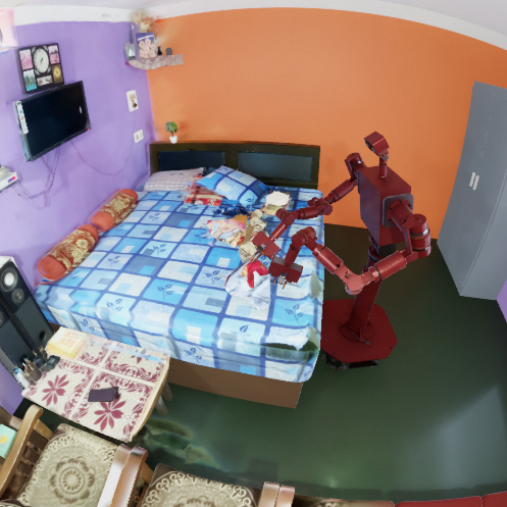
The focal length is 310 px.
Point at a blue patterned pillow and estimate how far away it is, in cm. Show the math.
Location: (238, 185)
Opposite edges: (210, 173), (261, 199)
Size in pixels = √((261 - 210)² + (199 - 173)²) = 57 px
Real size ≈ 51.5 cm
Depth = focal length × real size / size in pixels = 310 × 51.5 / 57 = 280.1 cm
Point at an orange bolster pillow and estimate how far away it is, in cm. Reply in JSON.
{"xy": [53, 270], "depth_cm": 188.5}
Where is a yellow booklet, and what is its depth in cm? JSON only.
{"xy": [70, 345], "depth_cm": 167.8}
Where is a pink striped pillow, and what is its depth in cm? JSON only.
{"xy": [172, 179], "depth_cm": 288.6}
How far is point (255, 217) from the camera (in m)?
2.285
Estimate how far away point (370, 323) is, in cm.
192.9
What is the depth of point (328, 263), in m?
1.140
